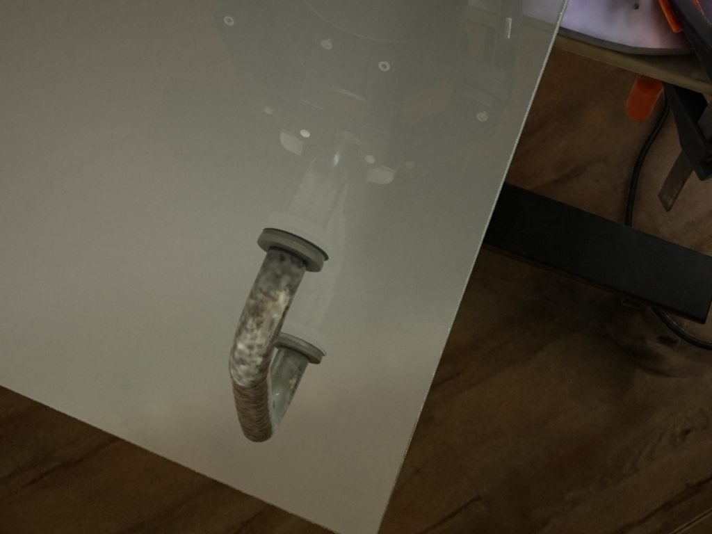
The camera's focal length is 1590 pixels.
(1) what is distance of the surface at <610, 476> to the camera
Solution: 1.85 metres.
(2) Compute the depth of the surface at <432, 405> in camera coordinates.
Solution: 1.87 metres.
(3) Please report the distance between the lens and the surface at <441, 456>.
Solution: 1.85 metres.
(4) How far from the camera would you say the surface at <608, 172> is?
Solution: 1.95 metres.
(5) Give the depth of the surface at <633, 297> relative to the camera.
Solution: 1.77 metres.
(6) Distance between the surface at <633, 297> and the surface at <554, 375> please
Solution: 0.16 metres.
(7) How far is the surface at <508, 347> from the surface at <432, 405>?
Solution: 0.12 metres.
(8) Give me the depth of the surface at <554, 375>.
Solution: 1.88 metres.
